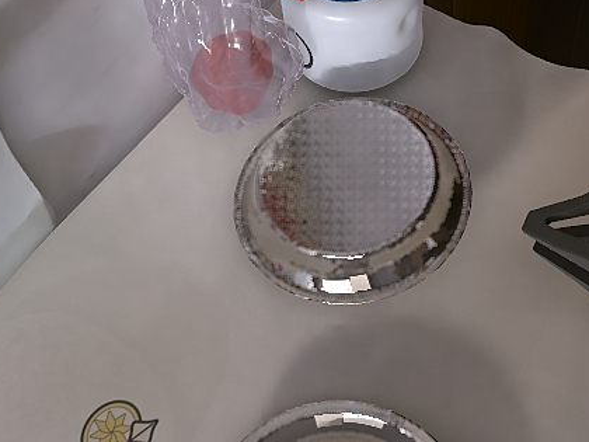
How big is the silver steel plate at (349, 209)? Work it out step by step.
Actual size: about 16.0 cm
Opposite edges: (233, 200), (471, 200)
Size in pixels = 471 - 233 = 238 px
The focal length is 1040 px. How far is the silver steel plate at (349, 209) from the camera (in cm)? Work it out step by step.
Distance from the camera = focal length * actual size / size in pixels = 1040 * 16.0 / 238 = 69.9 cm
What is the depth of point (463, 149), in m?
0.750
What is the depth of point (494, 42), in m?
0.793
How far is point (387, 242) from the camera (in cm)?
64.4
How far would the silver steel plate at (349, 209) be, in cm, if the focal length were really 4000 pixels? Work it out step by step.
Distance from the camera = focal length * actual size / size in pixels = 4000 * 16.0 / 238 = 268.9 cm
